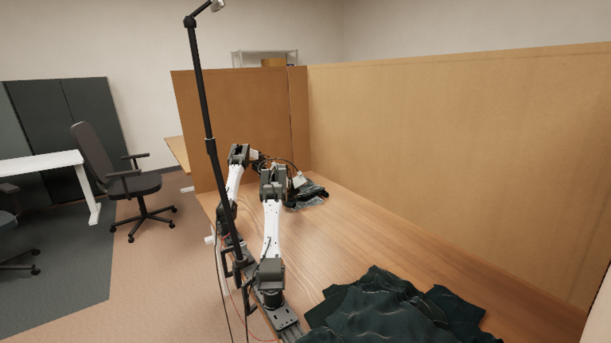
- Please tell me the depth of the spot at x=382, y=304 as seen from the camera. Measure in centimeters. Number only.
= 83.3
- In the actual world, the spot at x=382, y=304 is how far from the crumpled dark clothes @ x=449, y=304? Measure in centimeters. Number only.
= 21.0
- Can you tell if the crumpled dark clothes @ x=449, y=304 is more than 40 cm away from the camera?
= Yep.
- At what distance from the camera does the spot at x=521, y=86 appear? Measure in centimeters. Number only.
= 82.8
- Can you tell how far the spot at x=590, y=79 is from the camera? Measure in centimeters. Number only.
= 69.9
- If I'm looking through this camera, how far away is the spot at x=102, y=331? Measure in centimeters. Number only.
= 167.9
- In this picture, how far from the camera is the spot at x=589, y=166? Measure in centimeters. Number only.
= 73.7
